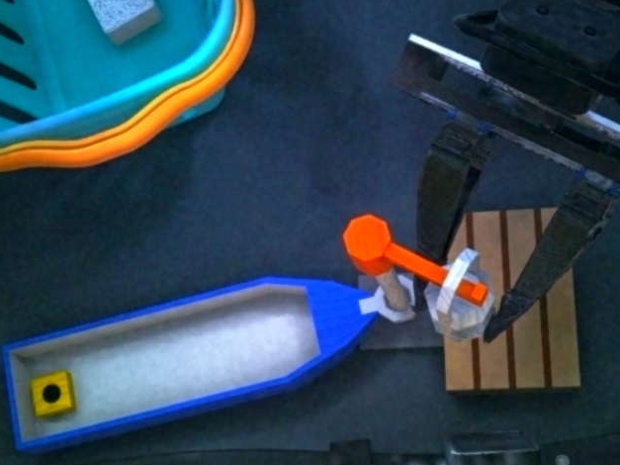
1. From pixel (x=402, y=179), how far is the boat seen at (x=214, y=370) in cm? Roughly is fine. Tell me briefly.
Roughly 16 cm in a straight line.
2. From pixel (x=399, y=10), how far is pixel (x=463, y=271) in cm? Roughly is fine. Tell me briefly.
Roughly 29 cm in a straight line.
3. From pixel (x=187, y=400), how far is pixel (x=58, y=204) in cm? Roughly is fine. Tell me briefly.
Roughly 15 cm in a straight line.
4. From pixel (x=324, y=438), how far is pixel (x=105, y=311) in cm? Roughly is fine. Tell me briefly.
Roughly 16 cm in a straight line.
